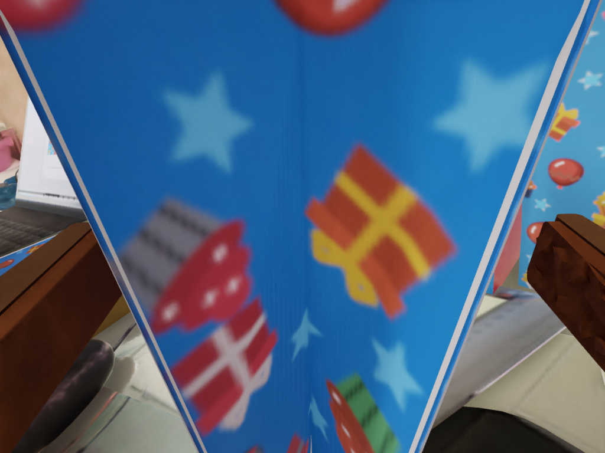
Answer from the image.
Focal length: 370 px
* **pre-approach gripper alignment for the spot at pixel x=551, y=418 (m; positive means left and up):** (-0.107, -0.120)
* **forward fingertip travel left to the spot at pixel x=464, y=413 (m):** 0.057
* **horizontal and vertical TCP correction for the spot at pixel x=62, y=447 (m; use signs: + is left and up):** (0.135, -0.167)
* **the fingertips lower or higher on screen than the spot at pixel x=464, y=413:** higher
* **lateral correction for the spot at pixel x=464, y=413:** right
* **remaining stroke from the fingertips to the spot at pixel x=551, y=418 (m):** 0.053
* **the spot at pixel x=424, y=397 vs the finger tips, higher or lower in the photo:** lower
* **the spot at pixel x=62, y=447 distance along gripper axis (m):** 0.064
